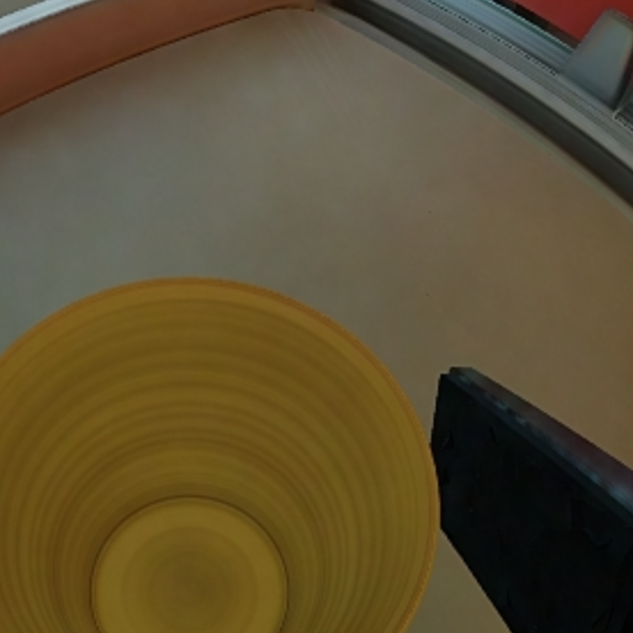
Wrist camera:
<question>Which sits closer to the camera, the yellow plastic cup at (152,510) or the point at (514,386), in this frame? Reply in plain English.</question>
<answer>Comparing the yellow plastic cup at (152,510) and the point at (514,386), the smaller distance from the camera belongs to the yellow plastic cup at (152,510).</answer>
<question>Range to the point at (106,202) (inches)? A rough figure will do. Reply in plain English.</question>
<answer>In this image, the depth of the point at (106,202) is roughly 15 inches.</answer>
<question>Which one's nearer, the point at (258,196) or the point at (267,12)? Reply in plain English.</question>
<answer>Weighing the point at (258,196) against the point at (267,12) for camera distance, the nearer is the point at (258,196).</answer>
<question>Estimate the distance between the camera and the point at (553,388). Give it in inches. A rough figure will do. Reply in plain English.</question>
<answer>Seen from the camera, the point at (553,388) lies at a depth of 13 inches.</answer>
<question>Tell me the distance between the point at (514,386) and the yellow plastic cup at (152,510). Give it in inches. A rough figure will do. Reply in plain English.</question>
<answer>The point at (514,386) and the yellow plastic cup at (152,510) sit about 9 inches from each other.</answer>
